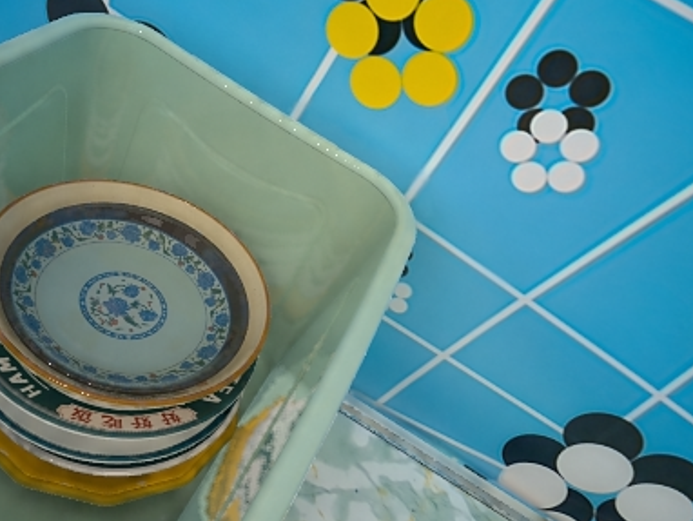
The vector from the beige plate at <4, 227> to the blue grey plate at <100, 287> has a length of 0.066 m.
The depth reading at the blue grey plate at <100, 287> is 0.389 m.
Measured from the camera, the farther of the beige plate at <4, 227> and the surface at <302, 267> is the surface at <302, 267>.
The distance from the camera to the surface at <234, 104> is 0.415 m.
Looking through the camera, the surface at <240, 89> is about 0.412 m away.
